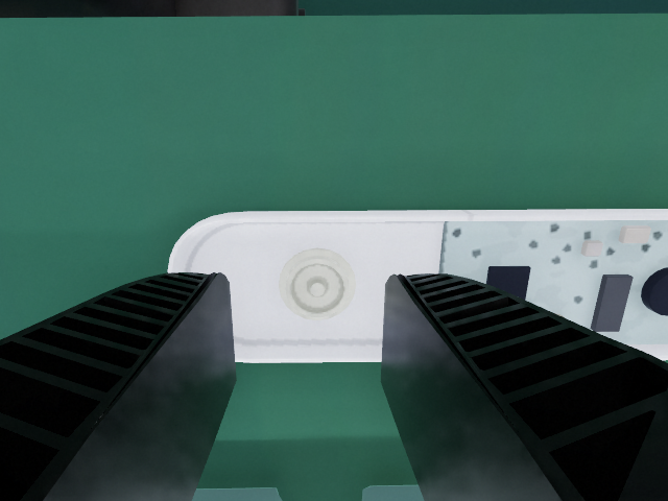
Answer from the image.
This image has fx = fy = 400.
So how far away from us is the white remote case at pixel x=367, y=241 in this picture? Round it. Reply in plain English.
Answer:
The white remote case at pixel x=367, y=241 appears at a camera distance of 9 cm.
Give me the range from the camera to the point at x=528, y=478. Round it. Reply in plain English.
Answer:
Relative to the camera, the point at x=528, y=478 sits at a depth of 3 cm.
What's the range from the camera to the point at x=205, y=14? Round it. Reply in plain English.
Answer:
The point at x=205, y=14 is at a depth of 49 cm.
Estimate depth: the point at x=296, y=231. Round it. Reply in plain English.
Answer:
Along the camera's viewing axis, the point at x=296, y=231 is 9 cm out.
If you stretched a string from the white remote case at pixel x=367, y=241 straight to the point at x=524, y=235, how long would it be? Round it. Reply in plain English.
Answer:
The vector from the white remote case at pixel x=367, y=241 to the point at x=524, y=235 has a length of 4 cm.
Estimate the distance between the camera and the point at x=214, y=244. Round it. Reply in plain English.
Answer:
Along the camera's viewing axis, the point at x=214, y=244 is 9 cm out.
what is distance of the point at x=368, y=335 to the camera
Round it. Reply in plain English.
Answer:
From the look of it, the point at x=368, y=335 is 10 cm from the camera.
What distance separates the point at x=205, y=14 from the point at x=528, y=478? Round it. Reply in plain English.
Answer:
Taking depth into account, the point at x=205, y=14 and the point at x=528, y=478 are 58 cm apart.
